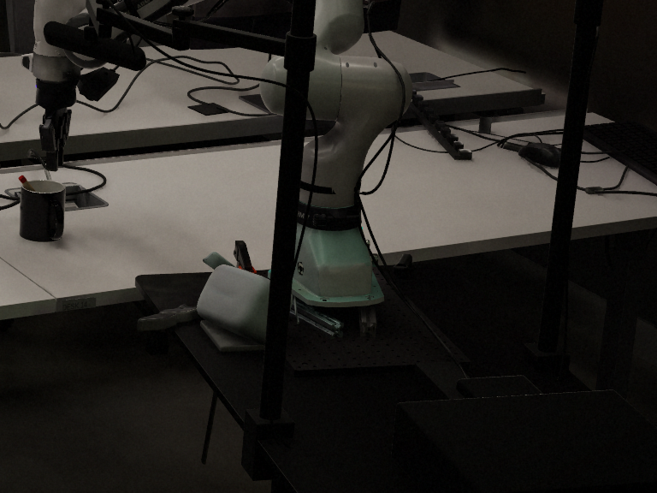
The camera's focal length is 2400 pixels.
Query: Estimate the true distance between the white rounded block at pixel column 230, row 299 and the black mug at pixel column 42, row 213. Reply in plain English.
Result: Around 0.66 metres, point to point.
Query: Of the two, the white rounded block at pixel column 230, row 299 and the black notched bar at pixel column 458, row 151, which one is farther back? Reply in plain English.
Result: The black notched bar is deeper.
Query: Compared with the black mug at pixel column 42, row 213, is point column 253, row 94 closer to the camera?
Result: no
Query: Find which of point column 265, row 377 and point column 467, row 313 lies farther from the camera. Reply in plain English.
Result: Point column 467, row 313 lies farther out.
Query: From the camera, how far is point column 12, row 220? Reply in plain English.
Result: Maybe 4.57 metres.
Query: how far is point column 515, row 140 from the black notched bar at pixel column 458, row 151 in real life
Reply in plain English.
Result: About 0.23 metres apart.
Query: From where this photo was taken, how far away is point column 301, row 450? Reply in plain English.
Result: Roughly 3.57 metres.
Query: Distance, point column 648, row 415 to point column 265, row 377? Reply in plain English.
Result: Just about 2.45 metres.
